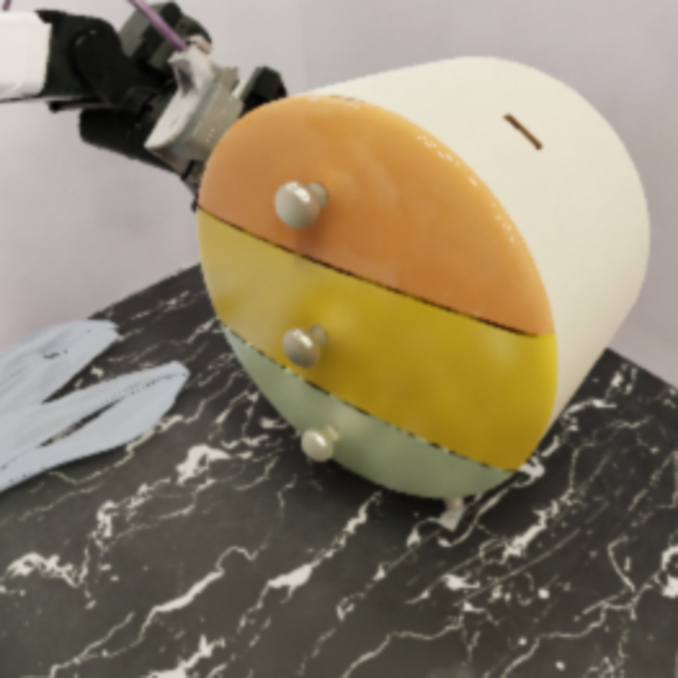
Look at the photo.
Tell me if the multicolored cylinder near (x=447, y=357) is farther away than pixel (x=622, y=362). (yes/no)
No.
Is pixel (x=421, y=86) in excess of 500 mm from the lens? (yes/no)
No.
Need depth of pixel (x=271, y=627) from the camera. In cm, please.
29.9
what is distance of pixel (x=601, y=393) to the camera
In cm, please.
44.4
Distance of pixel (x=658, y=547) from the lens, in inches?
12.7
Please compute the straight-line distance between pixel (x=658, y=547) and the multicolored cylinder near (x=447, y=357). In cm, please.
22.3
